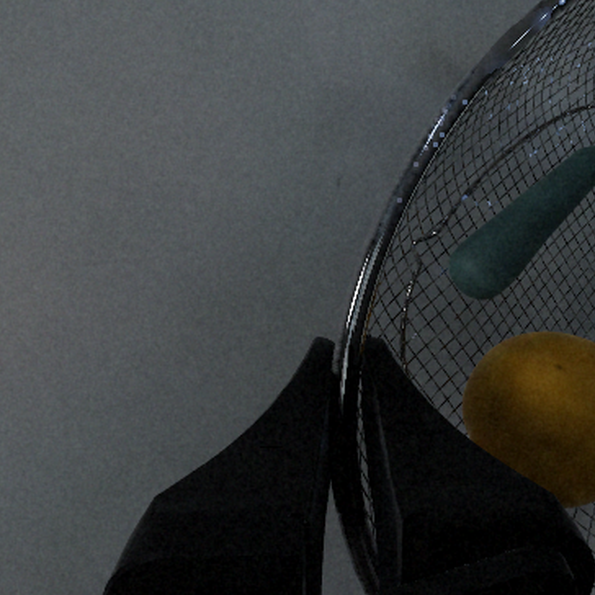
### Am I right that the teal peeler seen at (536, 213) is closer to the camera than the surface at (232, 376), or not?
Yes.

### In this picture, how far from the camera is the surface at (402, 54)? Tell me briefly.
8.0 inches, roughly.

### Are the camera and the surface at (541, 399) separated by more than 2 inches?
Yes.

